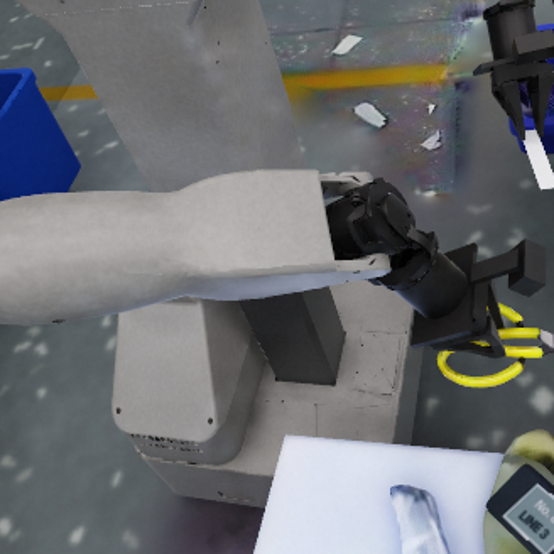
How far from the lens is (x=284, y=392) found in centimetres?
138.7

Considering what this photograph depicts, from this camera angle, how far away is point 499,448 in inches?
57.29

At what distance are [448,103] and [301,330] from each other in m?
1.16

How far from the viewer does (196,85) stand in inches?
30.74

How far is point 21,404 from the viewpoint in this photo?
6.016ft

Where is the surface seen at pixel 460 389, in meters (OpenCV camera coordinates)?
(0.397, 0.240, 1.553)

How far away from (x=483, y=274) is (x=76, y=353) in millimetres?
1437

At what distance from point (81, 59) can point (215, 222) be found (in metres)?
0.34

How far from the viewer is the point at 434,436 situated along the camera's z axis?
59.24 inches

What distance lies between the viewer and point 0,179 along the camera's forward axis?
1997mm

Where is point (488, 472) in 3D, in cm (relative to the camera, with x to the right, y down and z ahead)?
(27.3, 24.9, 92.6)

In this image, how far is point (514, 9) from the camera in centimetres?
85.1

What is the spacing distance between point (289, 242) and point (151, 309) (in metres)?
0.76

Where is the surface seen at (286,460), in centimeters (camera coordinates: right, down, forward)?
(1.4, 25.3, 100.8)

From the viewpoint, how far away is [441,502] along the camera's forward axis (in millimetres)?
919

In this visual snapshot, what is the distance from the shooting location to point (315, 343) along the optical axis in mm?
1256
